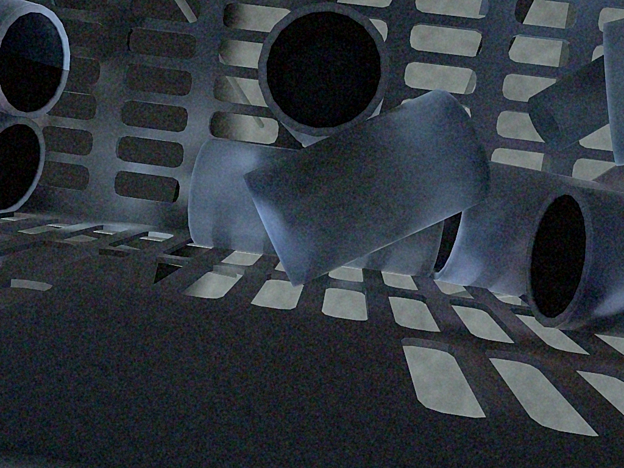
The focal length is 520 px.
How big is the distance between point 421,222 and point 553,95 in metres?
0.085

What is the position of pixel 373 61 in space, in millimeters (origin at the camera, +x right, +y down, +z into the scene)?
(21, -58, 175)

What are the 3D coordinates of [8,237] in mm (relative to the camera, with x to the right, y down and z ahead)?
(-101, 1, 174)

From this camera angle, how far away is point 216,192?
0.602 feet

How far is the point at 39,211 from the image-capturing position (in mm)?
226

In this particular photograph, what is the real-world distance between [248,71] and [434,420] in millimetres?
176

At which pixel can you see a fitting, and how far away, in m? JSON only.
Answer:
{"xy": [303, 205], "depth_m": 0.142}

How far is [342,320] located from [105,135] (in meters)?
0.152

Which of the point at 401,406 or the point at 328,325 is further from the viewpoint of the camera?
the point at 328,325

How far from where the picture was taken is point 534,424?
0.283ft

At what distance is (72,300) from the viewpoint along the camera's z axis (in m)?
0.118

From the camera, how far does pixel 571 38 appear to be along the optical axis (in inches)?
8.37

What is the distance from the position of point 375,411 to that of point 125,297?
0.070 m

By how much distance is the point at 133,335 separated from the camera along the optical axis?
10.2 centimetres

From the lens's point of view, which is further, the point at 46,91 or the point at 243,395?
the point at 46,91

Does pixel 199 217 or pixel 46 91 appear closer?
pixel 199 217

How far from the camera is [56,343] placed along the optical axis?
0.093 meters

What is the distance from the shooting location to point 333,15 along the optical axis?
6.57 inches
